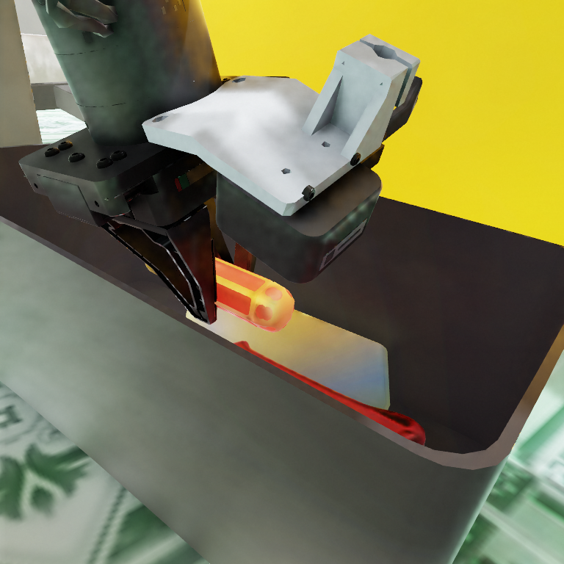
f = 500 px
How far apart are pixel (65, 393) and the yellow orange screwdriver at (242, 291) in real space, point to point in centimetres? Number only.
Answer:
8.8
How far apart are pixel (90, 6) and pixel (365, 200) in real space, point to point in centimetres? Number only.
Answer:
9.7
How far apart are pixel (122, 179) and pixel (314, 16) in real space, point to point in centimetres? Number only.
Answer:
13.1
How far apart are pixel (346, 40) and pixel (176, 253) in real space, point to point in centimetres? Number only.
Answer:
12.5
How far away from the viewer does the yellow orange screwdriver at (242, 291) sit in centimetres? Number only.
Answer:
23.3
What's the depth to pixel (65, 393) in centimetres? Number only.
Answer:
21.4
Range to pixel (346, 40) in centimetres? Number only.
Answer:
22.8
